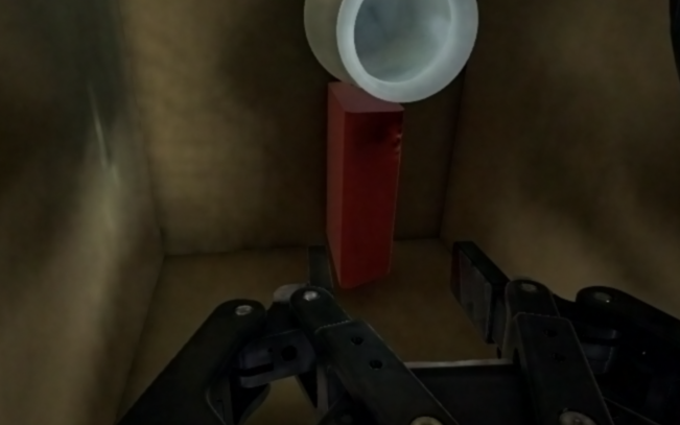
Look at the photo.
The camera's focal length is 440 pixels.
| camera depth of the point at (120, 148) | 22.4 centimeters. |
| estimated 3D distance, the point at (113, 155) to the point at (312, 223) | 14.5 centimeters. |
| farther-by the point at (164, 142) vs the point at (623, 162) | 10.7 centimeters. |
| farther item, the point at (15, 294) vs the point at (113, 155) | The point at (113, 155). |
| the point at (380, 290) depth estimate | 28.2 centimeters. |
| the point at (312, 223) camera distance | 31.9 centimeters. |
